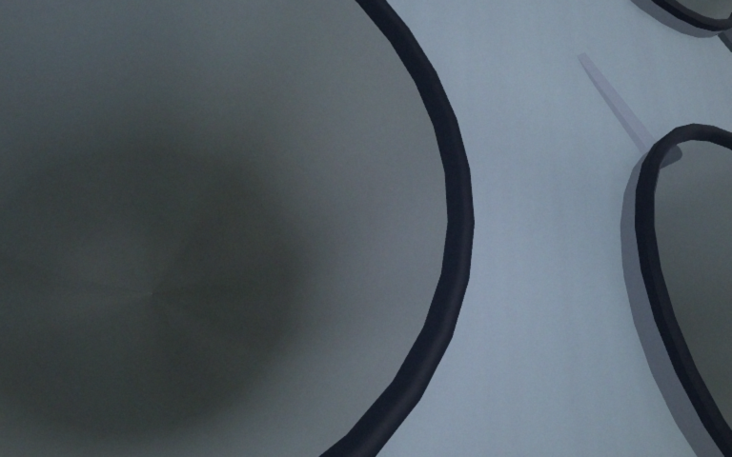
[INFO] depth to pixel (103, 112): 0.060 m.
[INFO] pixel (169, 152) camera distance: 0.071 m.
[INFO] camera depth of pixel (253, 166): 0.070 m.
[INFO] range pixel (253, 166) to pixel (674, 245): 0.078 m.
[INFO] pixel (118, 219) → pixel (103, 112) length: 0.021 m.
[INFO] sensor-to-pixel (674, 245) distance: 0.082 m.
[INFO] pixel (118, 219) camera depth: 0.074 m.
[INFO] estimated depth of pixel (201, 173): 0.074 m.
